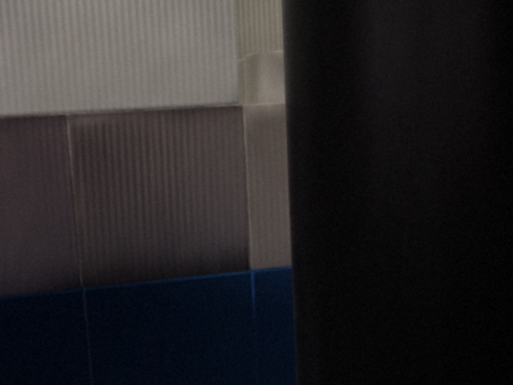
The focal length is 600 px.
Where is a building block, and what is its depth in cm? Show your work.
Pixel: (161, 202)
Endpoints: (75, 200), (245, 186)
Apparent size = sqrt((245 - 75)**2 + (200 - 186)**2) = 171 px
True size ~ 14.9 cm
Depth = focal length * true size / apparent size = 600 * 14.9 / 171 = 52.3 cm
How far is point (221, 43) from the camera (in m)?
0.517
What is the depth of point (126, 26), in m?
0.500
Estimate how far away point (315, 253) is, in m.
0.240
